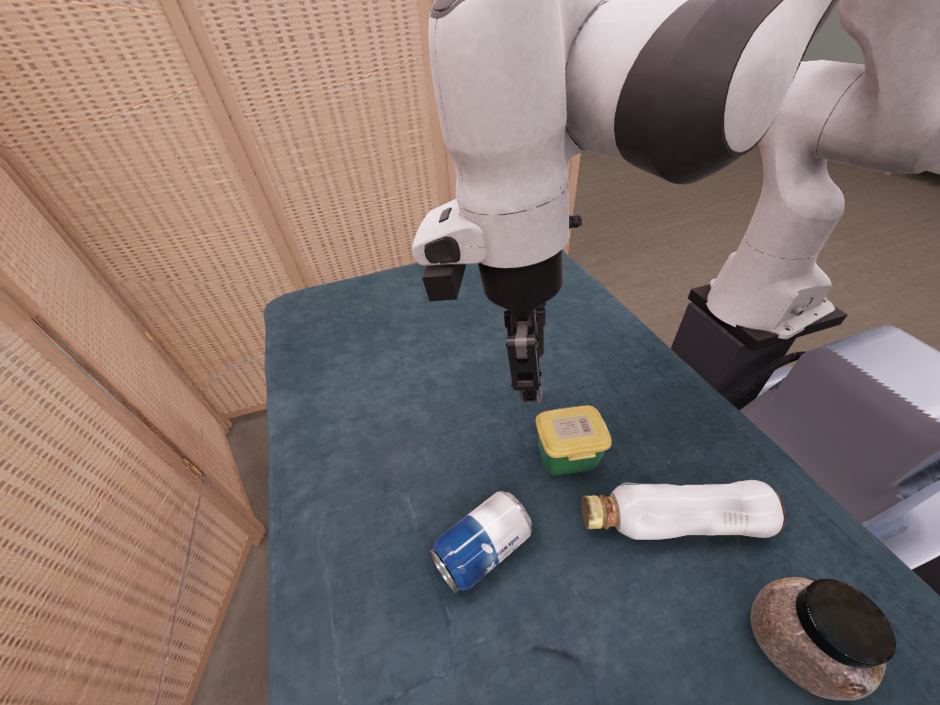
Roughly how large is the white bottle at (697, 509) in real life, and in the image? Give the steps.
True span ≈ 20.2 cm
Endpoints: (603, 511), (783, 508)
Span in pixels = √((783 - 603)² + (511 - 508)²) = 180 px
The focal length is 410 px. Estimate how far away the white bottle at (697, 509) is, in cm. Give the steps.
Depth = focal length · true span / span in pixels = 410 · 20.2 / 180 = 46.0 cm
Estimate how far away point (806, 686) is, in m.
0.381
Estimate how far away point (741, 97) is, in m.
0.212
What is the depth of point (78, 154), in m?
0.930
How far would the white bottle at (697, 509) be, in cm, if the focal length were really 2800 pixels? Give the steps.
Depth = focal length · true span / span in pixels = 2800 · 20.2 / 180 = 314.2 cm
